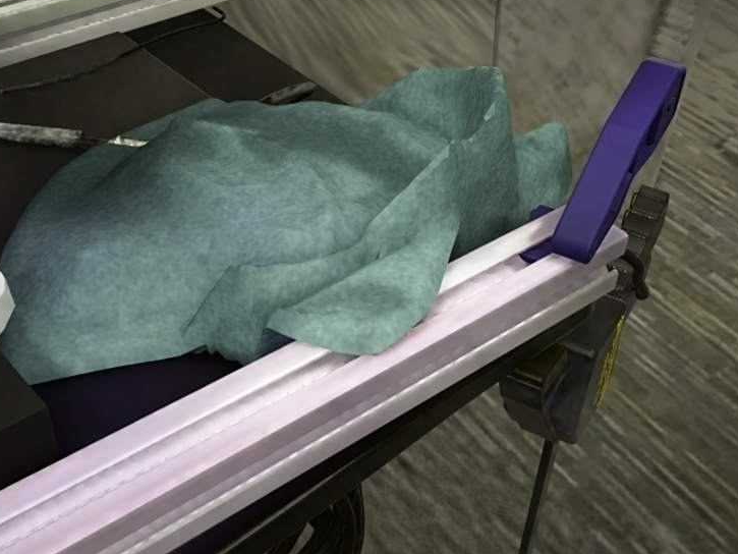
### Estimate how far from the lens the teal cloth seen at (193, 218) is. Report lengths in millimeters.
342 millimetres

### Less than 200 millimetres between the lens and pixel (215, 363)? Answer yes or no.
No

### What's the distance to pixel (718, 536) from the camera position? Report lengths in millimeters.
1358 millimetres

